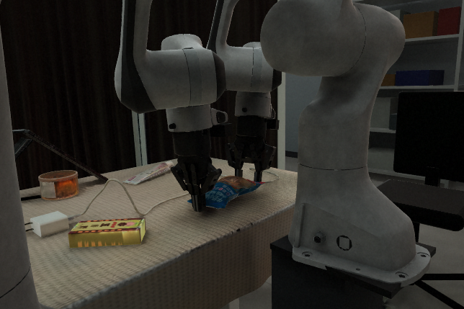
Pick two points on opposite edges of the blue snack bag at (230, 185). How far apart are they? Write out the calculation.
True size: about 6.1 cm
Opposite edges: (224, 176), (237, 197)
Apparent size = sqrt((237 - 224)^2 + (197 - 176)^2) = 25 px
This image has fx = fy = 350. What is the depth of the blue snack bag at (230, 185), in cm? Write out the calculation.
Depth = focal length * true size / apparent size = 350 * 6.1 / 25 = 85.4 cm
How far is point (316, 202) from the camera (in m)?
0.539
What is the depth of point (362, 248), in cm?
50.2
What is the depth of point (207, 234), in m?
0.650
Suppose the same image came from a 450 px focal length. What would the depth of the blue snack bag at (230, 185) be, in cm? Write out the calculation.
Depth = focal length * true size / apparent size = 450 * 6.1 / 25 = 109.8 cm
